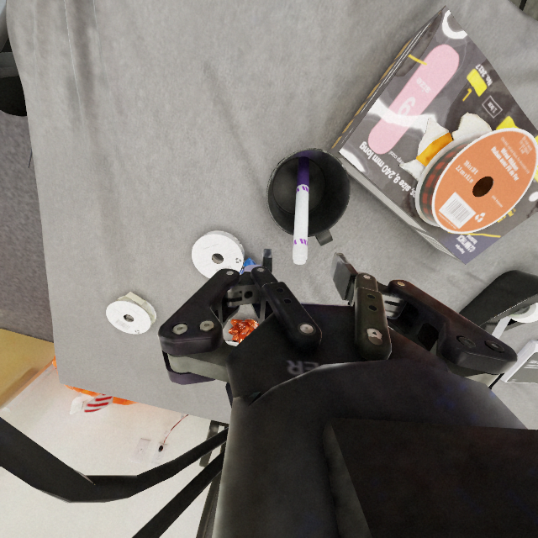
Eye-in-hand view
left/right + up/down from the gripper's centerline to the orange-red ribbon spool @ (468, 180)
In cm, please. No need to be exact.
Right by 17 cm, up by 6 cm
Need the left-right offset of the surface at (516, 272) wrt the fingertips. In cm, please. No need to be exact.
Right by 39 cm
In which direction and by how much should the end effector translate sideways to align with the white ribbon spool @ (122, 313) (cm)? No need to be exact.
Left by 31 cm
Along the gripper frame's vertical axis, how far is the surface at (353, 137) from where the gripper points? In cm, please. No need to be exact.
Up by 10 cm
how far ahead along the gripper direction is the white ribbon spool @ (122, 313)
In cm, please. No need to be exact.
14 cm
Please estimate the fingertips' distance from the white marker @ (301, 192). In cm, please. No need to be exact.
9 cm
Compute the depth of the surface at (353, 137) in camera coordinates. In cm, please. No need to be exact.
21 cm
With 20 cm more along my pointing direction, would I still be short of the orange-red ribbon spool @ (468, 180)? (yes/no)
No
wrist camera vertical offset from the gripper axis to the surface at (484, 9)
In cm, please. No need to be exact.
Up by 22 cm
